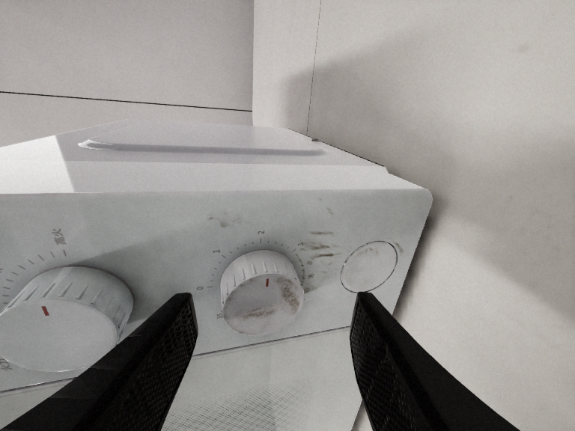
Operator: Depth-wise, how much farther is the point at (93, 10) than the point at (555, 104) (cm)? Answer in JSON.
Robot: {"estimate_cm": 57.5}
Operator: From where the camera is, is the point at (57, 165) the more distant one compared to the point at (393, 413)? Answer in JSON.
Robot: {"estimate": true}
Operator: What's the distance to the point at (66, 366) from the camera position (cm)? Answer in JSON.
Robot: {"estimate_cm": 9.2}
